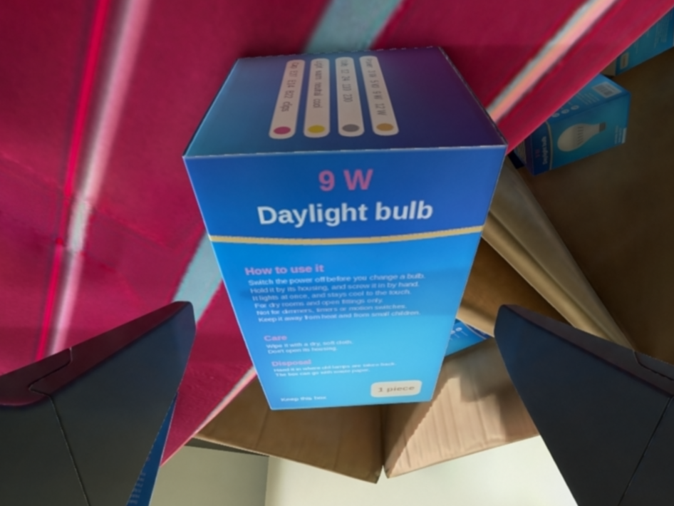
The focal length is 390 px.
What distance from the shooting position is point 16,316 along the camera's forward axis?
22.0 centimetres

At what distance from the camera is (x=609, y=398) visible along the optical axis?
0.236 ft

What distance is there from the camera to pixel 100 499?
0.222 ft

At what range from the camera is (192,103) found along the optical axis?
14.5cm

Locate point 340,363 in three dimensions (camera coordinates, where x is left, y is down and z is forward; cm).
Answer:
(-0.1, 4.0, 13.7)

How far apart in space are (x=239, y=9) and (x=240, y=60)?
0.045ft

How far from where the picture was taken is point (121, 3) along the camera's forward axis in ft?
0.41

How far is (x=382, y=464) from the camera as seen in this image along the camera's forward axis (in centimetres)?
58.0

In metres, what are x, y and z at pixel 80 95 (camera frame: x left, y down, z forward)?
(0.090, -0.055, 0.142)

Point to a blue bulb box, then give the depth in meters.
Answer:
(371, 199), 0.090 meters

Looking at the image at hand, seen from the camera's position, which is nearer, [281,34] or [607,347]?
[607,347]

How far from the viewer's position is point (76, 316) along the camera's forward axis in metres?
0.22

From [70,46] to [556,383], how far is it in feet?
0.56

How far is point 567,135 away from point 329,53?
0.44 m

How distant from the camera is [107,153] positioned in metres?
0.16

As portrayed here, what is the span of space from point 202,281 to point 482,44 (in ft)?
0.53

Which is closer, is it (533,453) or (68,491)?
(68,491)

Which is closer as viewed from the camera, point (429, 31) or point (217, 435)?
point (429, 31)
